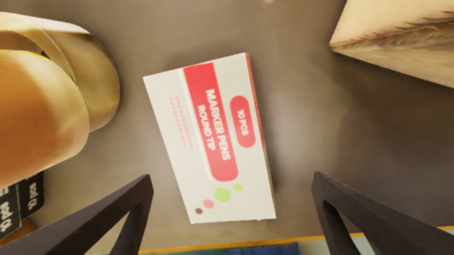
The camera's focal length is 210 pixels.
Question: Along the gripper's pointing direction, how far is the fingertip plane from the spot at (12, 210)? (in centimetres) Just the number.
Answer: 6.7

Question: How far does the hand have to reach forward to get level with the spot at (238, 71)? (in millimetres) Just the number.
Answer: 57

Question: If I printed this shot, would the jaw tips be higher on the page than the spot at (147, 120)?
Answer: no

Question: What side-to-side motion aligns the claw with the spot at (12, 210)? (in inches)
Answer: 9.3 to the left

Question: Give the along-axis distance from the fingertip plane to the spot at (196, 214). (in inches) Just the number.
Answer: 1.7

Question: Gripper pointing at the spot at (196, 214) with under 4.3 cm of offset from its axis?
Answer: no

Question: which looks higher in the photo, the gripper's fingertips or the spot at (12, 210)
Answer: the gripper's fingertips

